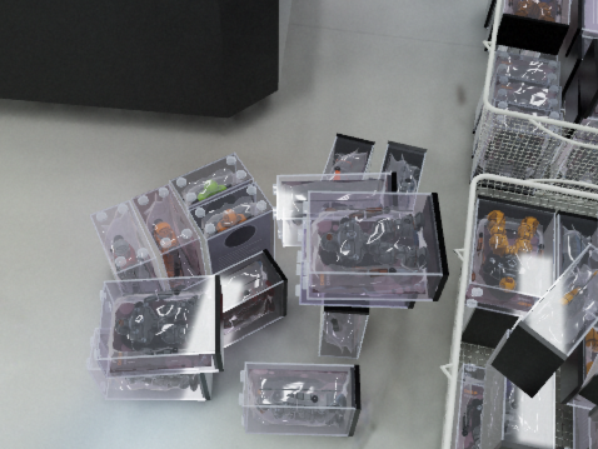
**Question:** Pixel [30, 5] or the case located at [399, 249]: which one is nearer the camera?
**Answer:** Pixel [30, 5] and the case located at [399, 249] differ in depth, and the closer of them is the case located at [399, 249].

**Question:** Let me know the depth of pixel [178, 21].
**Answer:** The range from the camera to pixel [178, 21] is 79.6 cm.

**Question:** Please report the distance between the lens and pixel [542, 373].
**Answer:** Pixel [542, 373] appears at a camera distance of 57.3 cm.

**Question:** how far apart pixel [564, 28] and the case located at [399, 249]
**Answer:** The distance from pixel [564, 28] to the case located at [399, 249] is 47.8 cm.

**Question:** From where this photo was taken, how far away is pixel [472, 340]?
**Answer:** The estimated depth of pixel [472, 340] from the camera is 77.6 cm.

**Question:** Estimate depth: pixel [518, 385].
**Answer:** Seen from the camera, pixel [518, 385] lies at a depth of 61.2 cm.

